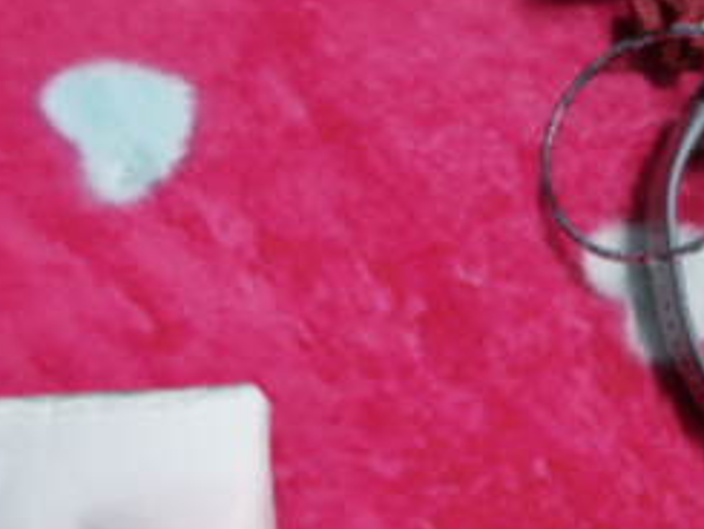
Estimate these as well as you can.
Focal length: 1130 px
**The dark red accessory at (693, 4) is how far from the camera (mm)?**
Roughly 236 mm.

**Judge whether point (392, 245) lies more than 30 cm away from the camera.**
no

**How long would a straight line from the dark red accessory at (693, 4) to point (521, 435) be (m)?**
Approximately 0.095 m.

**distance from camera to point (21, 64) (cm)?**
I'd say 24.3 cm.

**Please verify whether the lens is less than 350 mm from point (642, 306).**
yes

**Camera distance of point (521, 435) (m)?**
Its depth is about 0.229 m.

